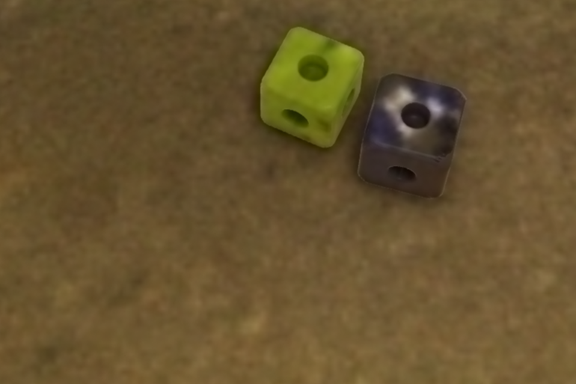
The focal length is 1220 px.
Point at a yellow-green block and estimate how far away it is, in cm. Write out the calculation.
Location: (317, 111)
Edge pixels: (290, 133), (330, 39)
Apparent span = sqrt((330 - 290)^2 + (133 - 39)^2) = 102 px
Actual span: about 4.4 cm
Distance = focal length * actual span / apparent span = 1220 * 4.4 / 102 = 52.6 cm
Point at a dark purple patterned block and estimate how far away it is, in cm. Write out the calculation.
Location: (421, 142)
Edge pixels: (397, 190), (424, 80)
Apparent span = sqrt((424 - 397)^2 + (190 - 80)^2) = 113 px
Actual span: about 4.7 cm
Distance = focal length * actual span / apparent span = 1220 * 4.7 / 113 = 50.7 cm
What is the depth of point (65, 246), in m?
0.490
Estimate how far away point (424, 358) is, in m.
0.464
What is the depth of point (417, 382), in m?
0.459
